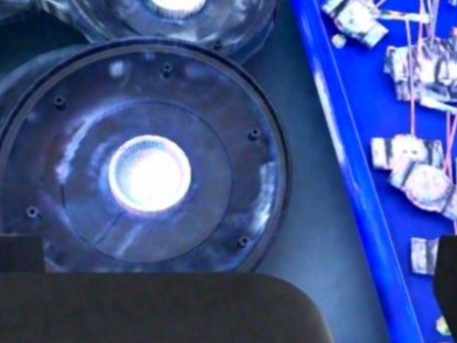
**gripper to the wired component at column 423, row 59: go left or go right?**
Right.

**gripper to the surface at column 122, row 109: go left or go right?**
Left.

**gripper to the surface at column 168, row 19: go left or go right?**
Left.

**vertical offset, wrist-cam image, gripper line to the wired component at column 423, row 59
Report lengths in cm.**
Up: 3.9 cm.

**How much more must the gripper move forward for its fingers to be level with the wired component at column 423, row 59? Report lengths in cm.**
18.7 cm.

**In the direction the gripper is pointing, how far off is the surface at column 122, row 109? Report lengths in cm.**
11.5 cm.

**gripper pushed 40 cm where it points... still short of the surface at column 168, row 19? (yes/no)**
No.

